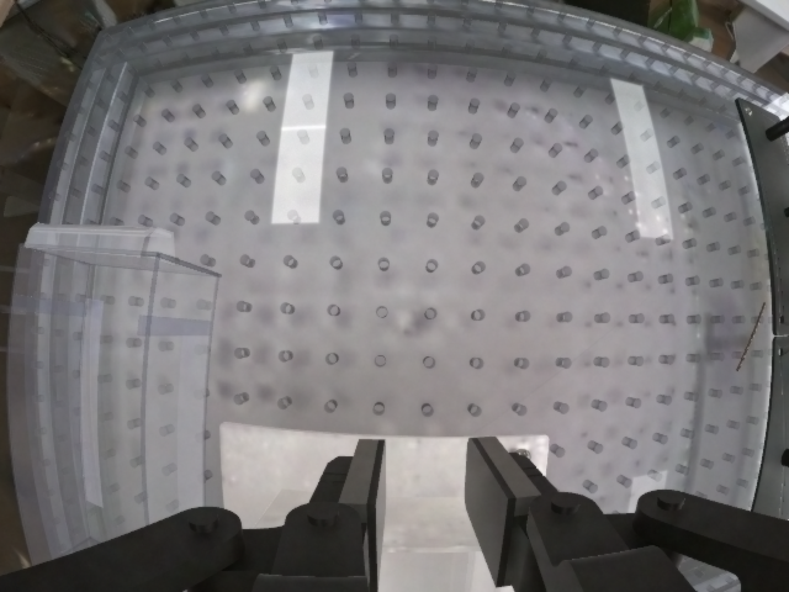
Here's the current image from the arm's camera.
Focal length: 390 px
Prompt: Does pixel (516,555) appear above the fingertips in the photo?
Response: no

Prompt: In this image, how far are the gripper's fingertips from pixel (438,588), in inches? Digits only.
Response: 5.8

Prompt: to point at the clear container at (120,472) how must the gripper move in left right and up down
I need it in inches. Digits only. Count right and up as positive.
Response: (-7.0, -2.4)

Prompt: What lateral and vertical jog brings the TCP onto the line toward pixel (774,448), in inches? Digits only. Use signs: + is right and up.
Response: (11.2, -2.8)

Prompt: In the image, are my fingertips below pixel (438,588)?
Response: no

